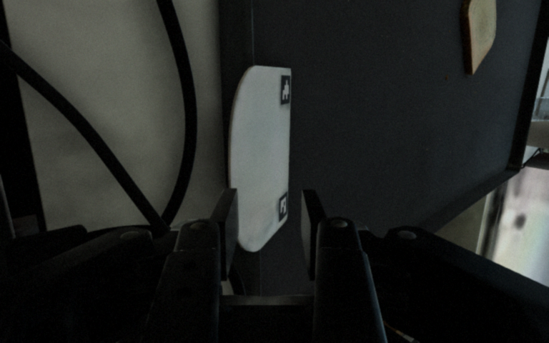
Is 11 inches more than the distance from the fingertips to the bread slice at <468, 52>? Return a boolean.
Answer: false
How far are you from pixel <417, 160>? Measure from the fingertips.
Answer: 13.4 inches
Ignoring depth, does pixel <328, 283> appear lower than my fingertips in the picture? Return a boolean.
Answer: true
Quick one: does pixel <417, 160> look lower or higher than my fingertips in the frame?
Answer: higher
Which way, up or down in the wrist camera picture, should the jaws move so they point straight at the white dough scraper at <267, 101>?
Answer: up
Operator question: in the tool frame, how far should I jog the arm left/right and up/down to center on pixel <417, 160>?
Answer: right 7.3 inches, then down 1.7 inches
